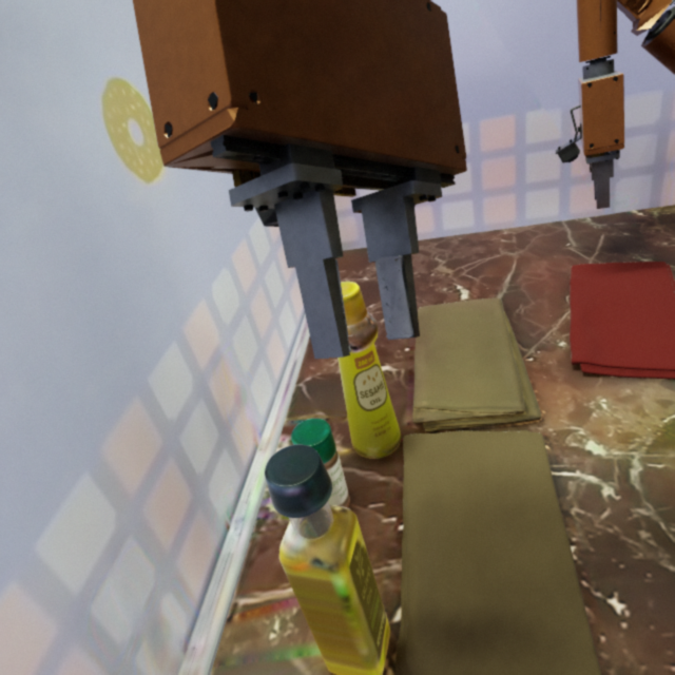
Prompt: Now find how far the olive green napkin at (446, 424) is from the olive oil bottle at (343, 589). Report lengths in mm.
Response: ~284 millimeters

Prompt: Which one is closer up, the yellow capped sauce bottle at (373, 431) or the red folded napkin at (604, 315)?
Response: the yellow capped sauce bottle

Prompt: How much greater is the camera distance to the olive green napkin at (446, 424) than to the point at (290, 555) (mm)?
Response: ~258 millimeters

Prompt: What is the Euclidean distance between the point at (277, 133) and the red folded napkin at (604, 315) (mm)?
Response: ~606 millimeters

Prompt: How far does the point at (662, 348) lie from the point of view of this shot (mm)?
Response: ~586 millimeters

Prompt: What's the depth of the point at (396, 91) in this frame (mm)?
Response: ~227 millimeters

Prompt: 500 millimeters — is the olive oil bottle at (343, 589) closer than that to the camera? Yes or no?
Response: yes

